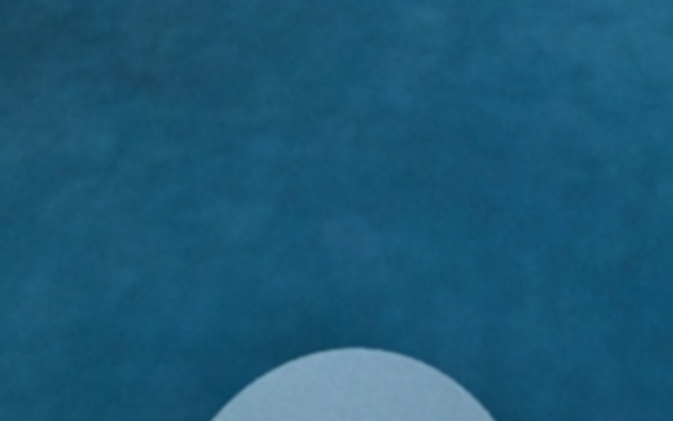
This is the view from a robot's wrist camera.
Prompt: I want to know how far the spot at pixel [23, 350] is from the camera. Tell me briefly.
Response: About 18 cm.

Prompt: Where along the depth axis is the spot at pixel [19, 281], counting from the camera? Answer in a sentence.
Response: That's 20 cm.

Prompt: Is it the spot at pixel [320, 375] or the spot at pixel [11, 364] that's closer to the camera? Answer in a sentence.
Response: The closer one is the spot at pixel [320, 375].

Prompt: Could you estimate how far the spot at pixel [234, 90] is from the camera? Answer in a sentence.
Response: That's 23 cm.

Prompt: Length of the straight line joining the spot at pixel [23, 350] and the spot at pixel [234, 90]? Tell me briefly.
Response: About 12 cm apart.

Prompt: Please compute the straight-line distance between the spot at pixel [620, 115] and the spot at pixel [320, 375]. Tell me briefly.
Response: About 16 cm.

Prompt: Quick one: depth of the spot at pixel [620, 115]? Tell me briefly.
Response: 20 cm or so.

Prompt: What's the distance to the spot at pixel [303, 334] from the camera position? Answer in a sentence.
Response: The spot at pixel [303, 334] sits about 17 cm away.

